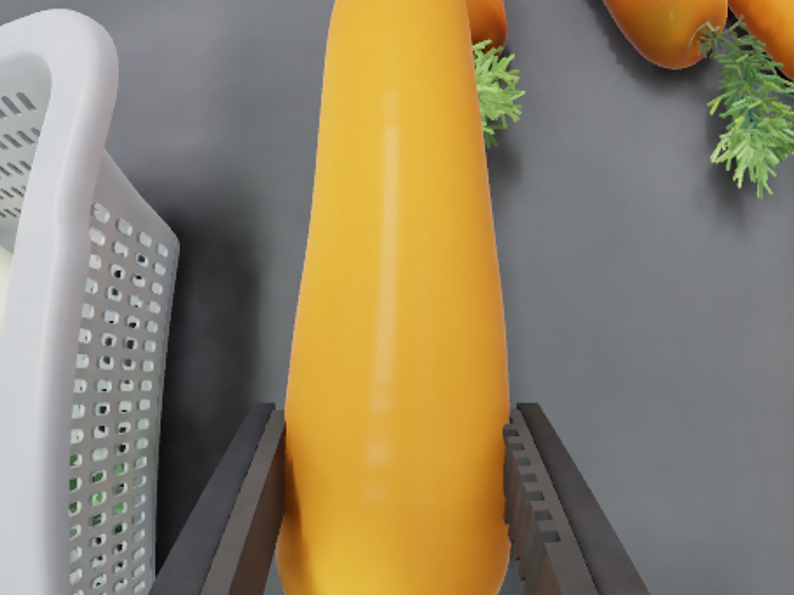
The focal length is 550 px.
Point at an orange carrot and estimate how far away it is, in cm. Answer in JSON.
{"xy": [356, 466], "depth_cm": 7.5}
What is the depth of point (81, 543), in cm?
14.1
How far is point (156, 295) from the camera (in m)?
0.193
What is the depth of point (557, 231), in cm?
19.0
